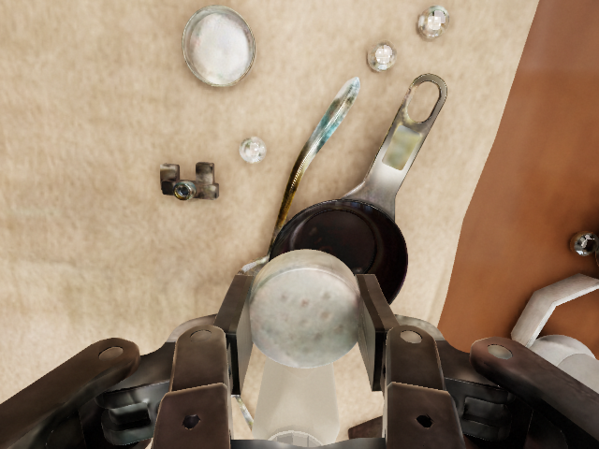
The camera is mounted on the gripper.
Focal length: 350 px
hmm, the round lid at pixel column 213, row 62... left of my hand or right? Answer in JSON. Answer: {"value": "left"}
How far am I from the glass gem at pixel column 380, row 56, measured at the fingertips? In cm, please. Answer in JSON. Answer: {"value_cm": 16.2}
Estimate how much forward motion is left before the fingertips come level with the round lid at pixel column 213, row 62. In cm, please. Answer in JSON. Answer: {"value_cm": 12.4}
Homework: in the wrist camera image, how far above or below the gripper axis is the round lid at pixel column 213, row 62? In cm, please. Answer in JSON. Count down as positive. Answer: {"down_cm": -9.8}
